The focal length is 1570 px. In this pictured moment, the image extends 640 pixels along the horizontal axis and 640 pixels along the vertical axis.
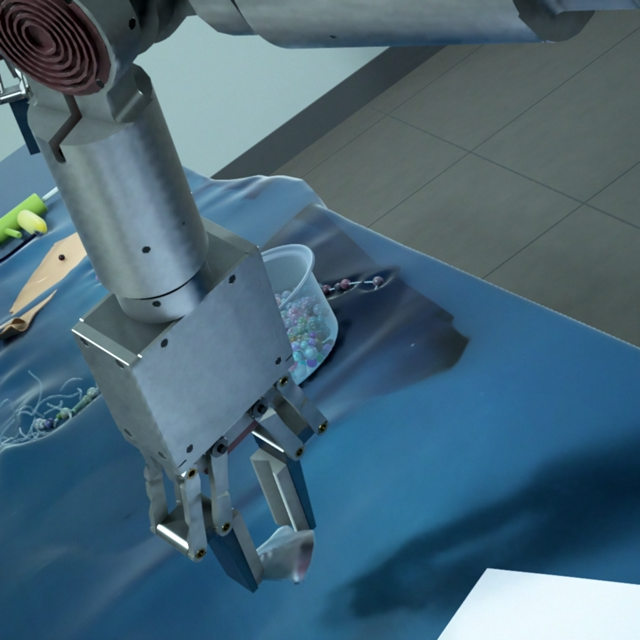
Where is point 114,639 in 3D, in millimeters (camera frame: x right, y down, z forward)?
(-129, 200, 981)

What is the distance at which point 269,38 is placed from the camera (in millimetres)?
535

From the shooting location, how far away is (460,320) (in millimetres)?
1070

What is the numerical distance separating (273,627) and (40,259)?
1014mm

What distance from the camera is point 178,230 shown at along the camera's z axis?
2.093 ft

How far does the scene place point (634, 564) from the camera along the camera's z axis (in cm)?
75.1

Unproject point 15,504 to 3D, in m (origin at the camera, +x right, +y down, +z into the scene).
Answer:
(-0.244, 0.148, 1.260)

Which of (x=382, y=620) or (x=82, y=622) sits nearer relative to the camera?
(x=382, y=620)

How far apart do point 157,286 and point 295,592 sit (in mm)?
318

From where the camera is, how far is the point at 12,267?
6.129 ft

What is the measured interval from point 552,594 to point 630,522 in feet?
0.178

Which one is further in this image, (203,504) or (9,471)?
(9,471)

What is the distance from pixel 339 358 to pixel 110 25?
59.6 cm

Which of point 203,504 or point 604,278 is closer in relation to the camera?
point 203,504

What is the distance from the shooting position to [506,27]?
1.561ft

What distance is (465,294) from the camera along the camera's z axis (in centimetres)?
110.1

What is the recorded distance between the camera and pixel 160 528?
0.773 meters
